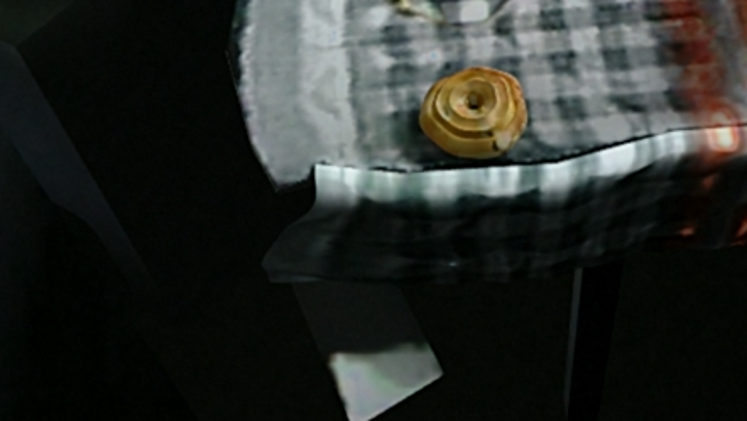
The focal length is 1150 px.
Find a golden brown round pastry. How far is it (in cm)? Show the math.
Pixel: (468, 115)
Edge pixels: (420, 106), (527, 117)
Size in pixels = √((527 − 420)² + (117 − 106)²) = 108 px
True size ≈ 3.9 cm
Distance from the camera = focal length × true size / size in pixels = 1150 × 3.9 / 108 = 41.5 cm
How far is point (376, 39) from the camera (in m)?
0.447
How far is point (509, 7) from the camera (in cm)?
44.6
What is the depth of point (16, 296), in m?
0.586
